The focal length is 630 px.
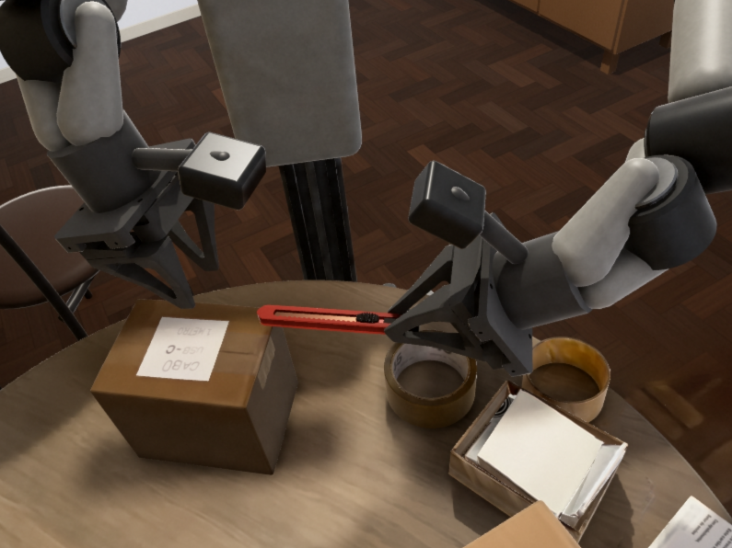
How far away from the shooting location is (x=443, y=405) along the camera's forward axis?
0.613 metres

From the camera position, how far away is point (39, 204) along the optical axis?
1.451 m

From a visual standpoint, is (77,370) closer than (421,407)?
No

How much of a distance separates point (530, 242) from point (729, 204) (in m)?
1.788

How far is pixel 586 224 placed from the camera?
15.38 inches

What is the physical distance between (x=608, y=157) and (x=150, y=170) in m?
1.959

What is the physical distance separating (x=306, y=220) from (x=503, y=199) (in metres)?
1.055

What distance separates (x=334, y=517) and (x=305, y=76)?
0.506 metres

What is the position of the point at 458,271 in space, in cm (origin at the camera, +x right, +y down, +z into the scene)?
(6.3, -0.2, 43.6)

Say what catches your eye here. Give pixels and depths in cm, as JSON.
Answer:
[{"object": "red utility knife", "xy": [369, 325], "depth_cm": 48.8}, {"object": "chair", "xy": [17, 266], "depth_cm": 131.2}, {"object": "brown packing tape roll", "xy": [459, 406], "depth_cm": 62.9}, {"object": "small brown box", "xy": [177, 404], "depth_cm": 54.3}]

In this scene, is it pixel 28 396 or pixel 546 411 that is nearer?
pixel 546 411

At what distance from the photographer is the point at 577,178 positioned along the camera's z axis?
2.053 m

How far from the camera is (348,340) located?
0.729 meters

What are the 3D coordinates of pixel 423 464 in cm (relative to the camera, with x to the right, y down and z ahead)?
(5.6, 18.7, 61.9)

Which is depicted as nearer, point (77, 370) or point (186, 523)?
point (186, 523)

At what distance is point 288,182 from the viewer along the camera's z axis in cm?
103.2

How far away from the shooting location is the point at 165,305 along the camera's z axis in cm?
61.6

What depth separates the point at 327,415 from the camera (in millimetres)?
665
